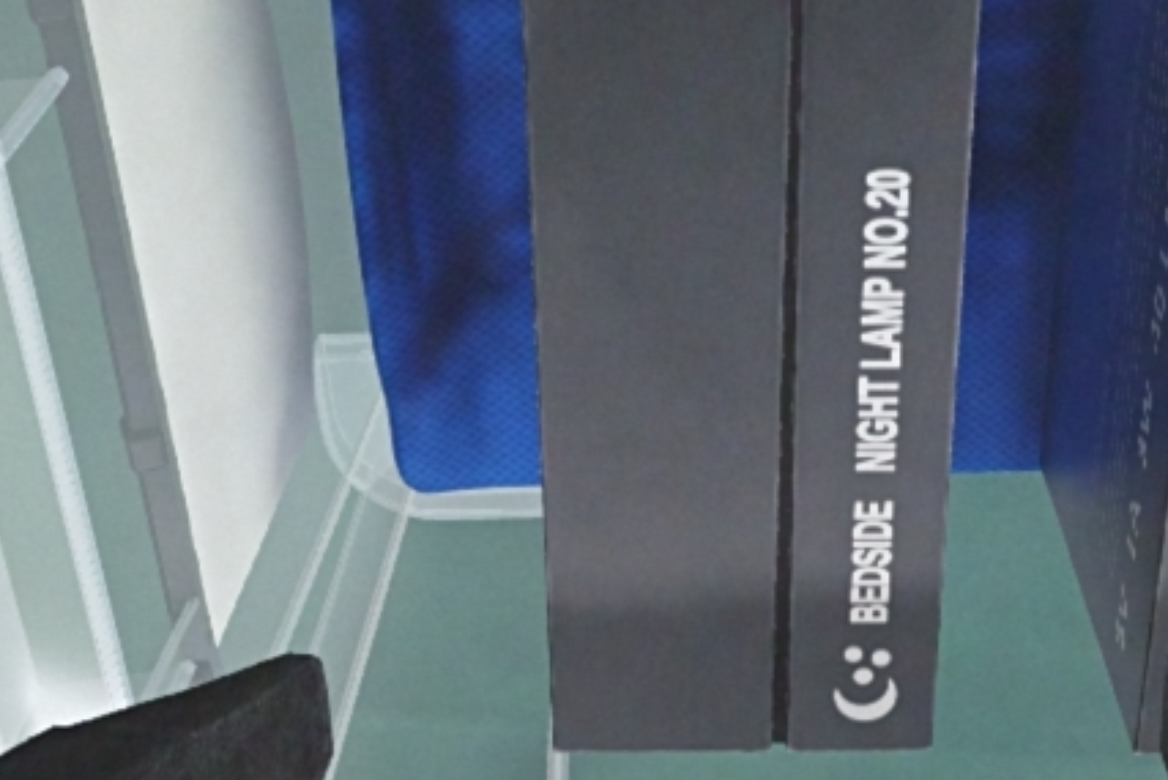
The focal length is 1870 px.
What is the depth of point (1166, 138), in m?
0.236
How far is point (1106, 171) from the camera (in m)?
0.273
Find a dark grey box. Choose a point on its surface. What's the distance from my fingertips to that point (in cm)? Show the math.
Where the fingertips would meet: at (741, 668), depth ≈ 16.1 cm
Dark grey box: at (687, 138), depth ≈ 21.6 cm
Ahead = object depth - fingertip depth = 21.6 - 16.1 = 5.5 cm
Right of the fingertips ≈ -0.6 cm
Down from the fingertips ≈ -5.9 cm
Distance = √(ahead² + right² + down²) = √(5.5² + (-0.6)² + (-5.9)²) = 8.1 cm
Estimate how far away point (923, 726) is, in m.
0.257
